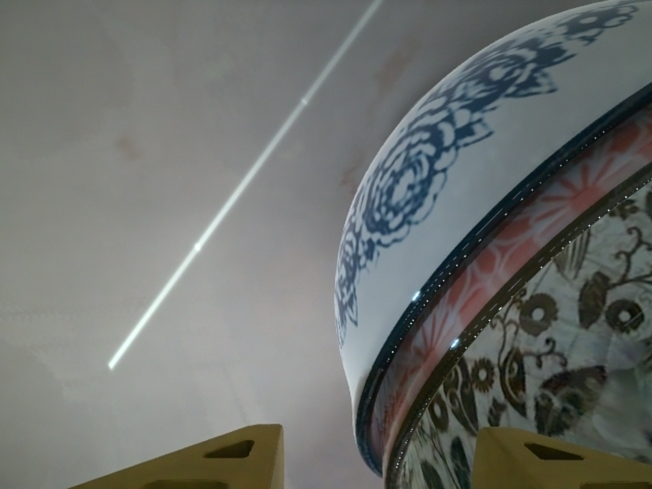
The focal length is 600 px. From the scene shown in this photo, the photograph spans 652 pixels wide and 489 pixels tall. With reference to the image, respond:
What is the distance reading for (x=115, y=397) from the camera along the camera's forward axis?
0.546ft

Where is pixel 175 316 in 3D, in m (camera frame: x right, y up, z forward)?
(-0.039, -0.019, 0.155)

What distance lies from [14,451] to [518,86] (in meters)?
0.159

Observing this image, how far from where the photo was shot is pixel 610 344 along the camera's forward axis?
0.522ft

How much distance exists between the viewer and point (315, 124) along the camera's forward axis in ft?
0.437

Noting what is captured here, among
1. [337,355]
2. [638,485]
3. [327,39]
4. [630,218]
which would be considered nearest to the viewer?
[638,485]

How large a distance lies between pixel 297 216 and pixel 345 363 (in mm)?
50

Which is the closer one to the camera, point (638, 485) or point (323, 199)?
point (638, 485)

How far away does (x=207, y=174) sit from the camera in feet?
0.427

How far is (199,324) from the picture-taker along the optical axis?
16.1 centimetres

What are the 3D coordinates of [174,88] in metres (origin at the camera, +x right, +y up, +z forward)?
(-0.029, 0.030, 0.114)

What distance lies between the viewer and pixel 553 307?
0.157m

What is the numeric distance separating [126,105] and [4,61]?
21mm

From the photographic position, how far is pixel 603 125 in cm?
7.3

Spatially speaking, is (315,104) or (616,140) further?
(315,104)

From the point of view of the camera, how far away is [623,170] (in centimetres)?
6.8

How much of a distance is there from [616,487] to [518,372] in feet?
0.286
